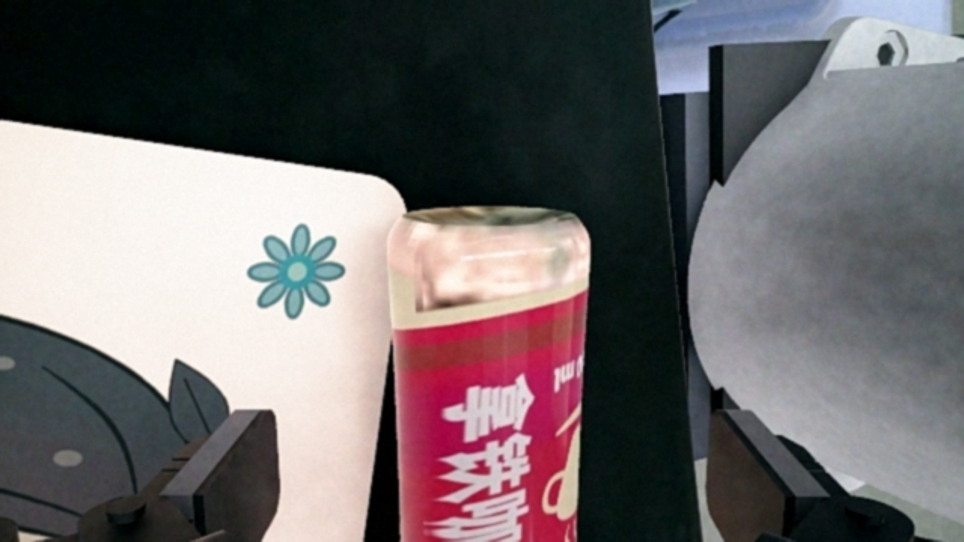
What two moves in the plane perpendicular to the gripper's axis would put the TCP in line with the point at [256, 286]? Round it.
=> Left: 7cm, up: 2cm.
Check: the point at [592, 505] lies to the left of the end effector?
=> No.
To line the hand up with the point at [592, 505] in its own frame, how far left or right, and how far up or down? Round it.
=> Right: 4cm, down: 7cm.
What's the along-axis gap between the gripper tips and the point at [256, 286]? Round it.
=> About 7cm.
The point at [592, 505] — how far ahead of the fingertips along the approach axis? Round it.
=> About 11cm.
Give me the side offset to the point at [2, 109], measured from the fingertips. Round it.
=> Left: 13cm.
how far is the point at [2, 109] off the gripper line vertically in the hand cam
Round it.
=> Up: 7cm.
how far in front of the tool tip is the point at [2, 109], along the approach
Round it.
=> About 5cm.
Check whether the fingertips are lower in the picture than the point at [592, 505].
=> No.
